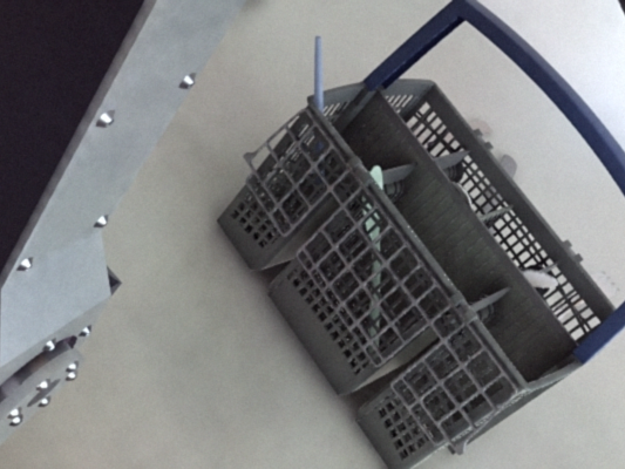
Along the camera's viewing axis, the gray cutlery basket at [440, 321] is 57.5 cm out.
The depth of point [285, 319] is 64.9 cm.
The blue stick at [317, 100] sits 59.7 cm from the camera.
